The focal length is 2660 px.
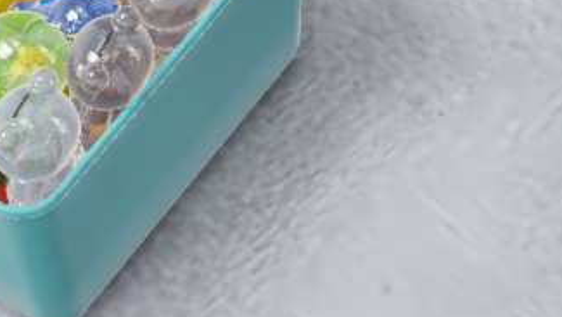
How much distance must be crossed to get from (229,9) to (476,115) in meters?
0.295

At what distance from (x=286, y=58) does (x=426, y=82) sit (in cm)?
13.0

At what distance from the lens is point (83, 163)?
6.922 ft

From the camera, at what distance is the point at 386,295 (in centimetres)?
230.6

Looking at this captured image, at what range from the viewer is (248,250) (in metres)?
2.338

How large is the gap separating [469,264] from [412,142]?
0.442ft

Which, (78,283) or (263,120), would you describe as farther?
(263,120)

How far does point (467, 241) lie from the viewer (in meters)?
2.330

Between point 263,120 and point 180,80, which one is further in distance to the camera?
point 263,120

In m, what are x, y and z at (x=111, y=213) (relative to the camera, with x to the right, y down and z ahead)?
(-0.142, 0.047, 2.234)

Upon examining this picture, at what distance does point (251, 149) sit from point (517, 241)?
0.838 ft

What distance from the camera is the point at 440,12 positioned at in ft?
8.074

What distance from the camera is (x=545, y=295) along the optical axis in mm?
2298

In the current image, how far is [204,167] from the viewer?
7.828ft

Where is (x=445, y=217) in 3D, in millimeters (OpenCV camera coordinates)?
(145, 52, 2345)

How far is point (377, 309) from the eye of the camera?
2.300m
